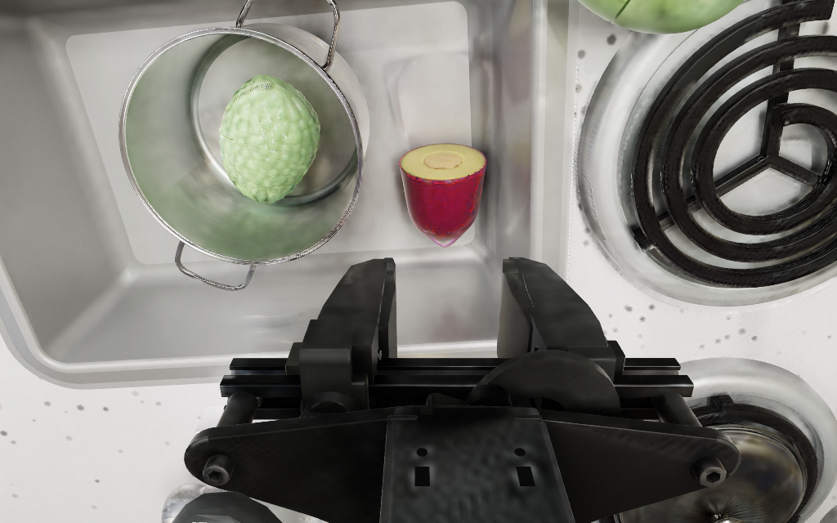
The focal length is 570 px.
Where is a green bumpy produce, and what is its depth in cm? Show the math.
Pixel: (277, 118)
Edge pixels: (236, 188), (296, 90)
Span in the image = sqrt((296 - 236)^2 + (188 - 90)^2) = 115 px
True span ≈ 5.1 cm
Depth = focal length * true span / span in the image = 570 * 5.1 / 115 = 25.3 cm
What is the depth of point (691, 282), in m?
0.231
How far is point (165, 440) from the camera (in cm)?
28.6
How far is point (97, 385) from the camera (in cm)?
27.0
